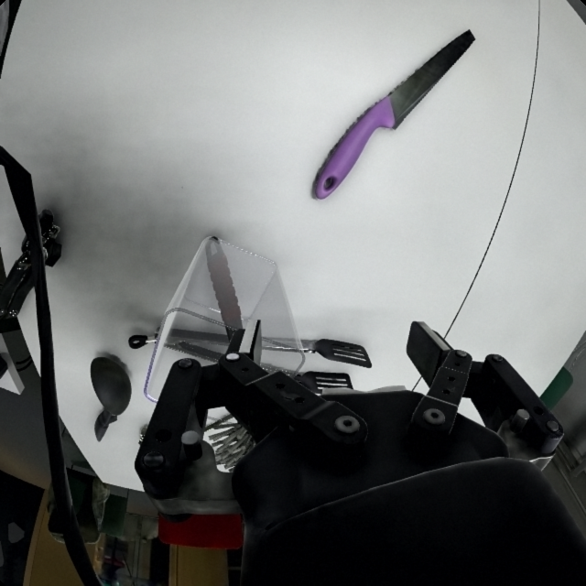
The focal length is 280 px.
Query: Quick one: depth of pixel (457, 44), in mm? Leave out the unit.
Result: 213
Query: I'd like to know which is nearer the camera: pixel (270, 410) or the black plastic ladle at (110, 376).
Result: pixel (270, 410)
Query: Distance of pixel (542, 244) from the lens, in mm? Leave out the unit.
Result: 384
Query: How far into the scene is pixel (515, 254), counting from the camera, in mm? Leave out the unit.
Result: 385
